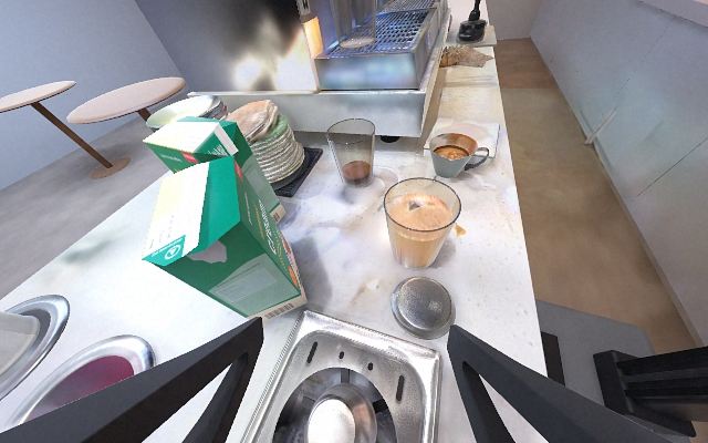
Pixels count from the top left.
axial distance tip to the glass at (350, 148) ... 0.250 m
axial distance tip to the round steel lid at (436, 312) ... 0.111 m
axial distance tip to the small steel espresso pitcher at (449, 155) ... 0.302 m
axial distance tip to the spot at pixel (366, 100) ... 0.336 m
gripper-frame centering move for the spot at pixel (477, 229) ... right by 0.168 m, down by 0.014 m
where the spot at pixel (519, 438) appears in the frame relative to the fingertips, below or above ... below
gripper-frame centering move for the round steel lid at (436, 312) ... right by 0.084 m, down by 0.076 m
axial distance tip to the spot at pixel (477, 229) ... 0.208 m
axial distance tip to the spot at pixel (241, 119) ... 0.320 m
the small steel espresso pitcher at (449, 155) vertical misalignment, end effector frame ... up by 0.088 m
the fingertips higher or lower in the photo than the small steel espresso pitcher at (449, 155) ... lower
